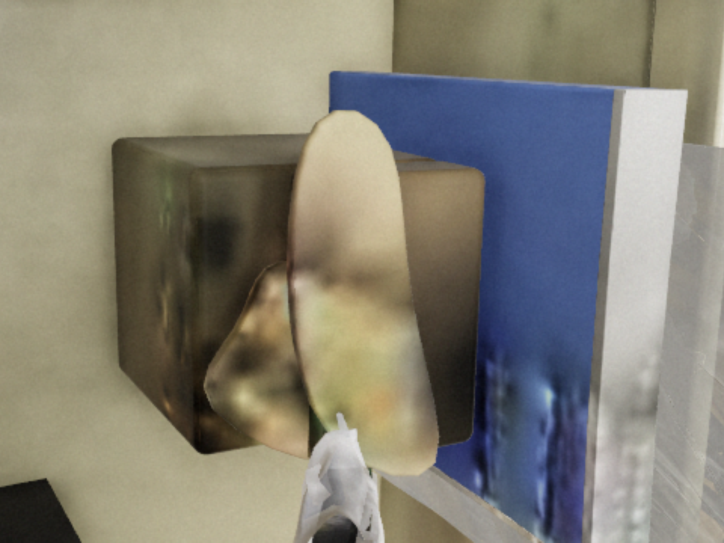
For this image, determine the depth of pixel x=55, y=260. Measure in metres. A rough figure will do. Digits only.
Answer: 0.36
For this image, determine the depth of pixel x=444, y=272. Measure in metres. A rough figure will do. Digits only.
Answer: 0.30
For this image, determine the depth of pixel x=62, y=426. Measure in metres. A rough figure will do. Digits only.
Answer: 0.37
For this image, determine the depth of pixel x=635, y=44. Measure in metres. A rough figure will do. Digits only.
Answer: 0.28
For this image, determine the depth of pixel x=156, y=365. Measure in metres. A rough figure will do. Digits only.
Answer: 0.33
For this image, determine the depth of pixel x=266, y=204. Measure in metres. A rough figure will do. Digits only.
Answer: 0.29
